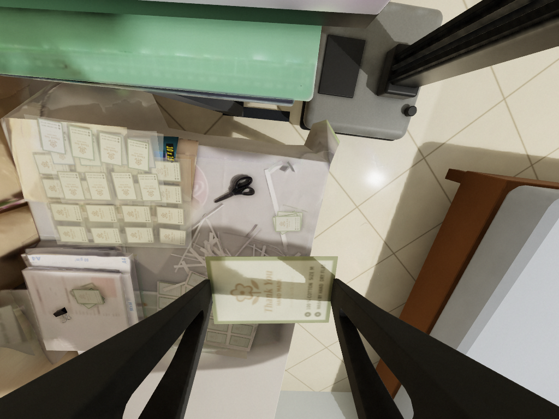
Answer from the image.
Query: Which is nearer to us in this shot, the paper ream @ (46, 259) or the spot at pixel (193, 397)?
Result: paper ream @ (46, 259)
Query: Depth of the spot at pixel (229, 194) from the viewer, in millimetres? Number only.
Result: 501
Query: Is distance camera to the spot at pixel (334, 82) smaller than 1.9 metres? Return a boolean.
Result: True
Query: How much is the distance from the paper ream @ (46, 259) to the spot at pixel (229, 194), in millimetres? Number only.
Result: 470
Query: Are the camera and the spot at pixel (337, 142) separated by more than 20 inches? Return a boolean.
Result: True
